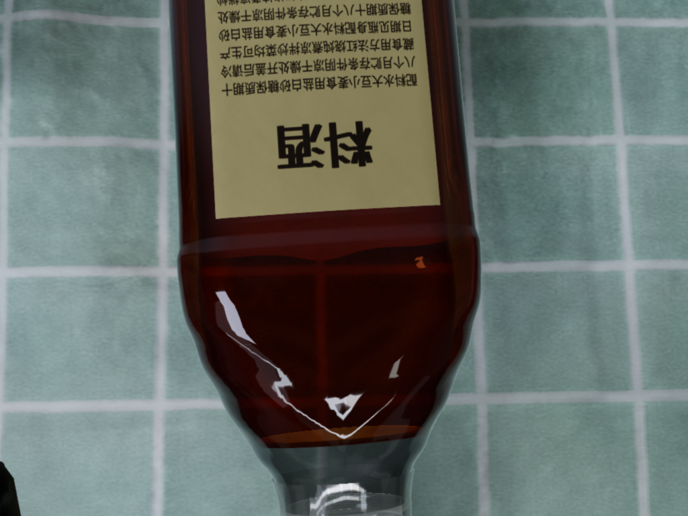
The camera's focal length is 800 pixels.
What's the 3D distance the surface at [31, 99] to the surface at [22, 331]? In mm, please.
70

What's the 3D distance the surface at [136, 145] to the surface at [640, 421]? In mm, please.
173

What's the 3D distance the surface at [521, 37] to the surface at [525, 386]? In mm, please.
109

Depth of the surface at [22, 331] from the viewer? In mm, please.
234

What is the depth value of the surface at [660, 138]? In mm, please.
249

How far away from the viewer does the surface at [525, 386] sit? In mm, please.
237

